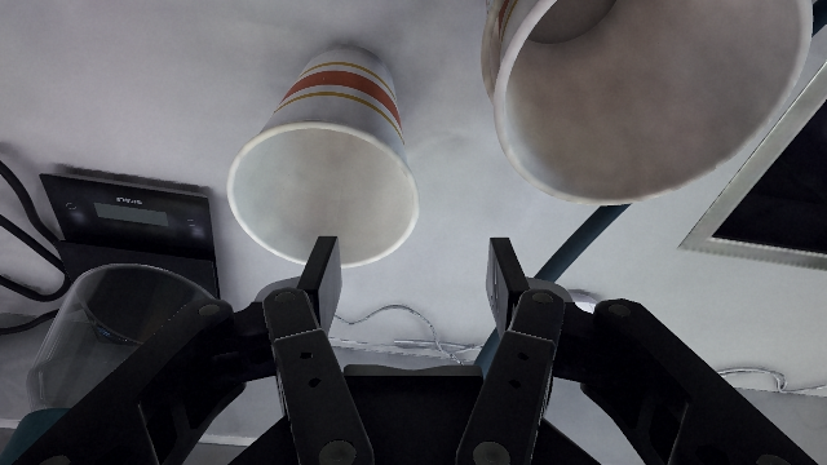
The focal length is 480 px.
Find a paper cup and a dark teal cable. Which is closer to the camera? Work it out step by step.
Paper cup: at (321, 156), depth: about 30.1 cm
Dark teal cable: at (609, 213), depth: about 20.4 cm
Depths: 20.4 < 30.1
Closer to the camera: dark teal cable
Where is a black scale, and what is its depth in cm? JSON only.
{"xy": [184, 249], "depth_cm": 38.5}
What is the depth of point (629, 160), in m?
0.183
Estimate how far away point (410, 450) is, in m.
0.087
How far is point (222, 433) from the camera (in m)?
0.421
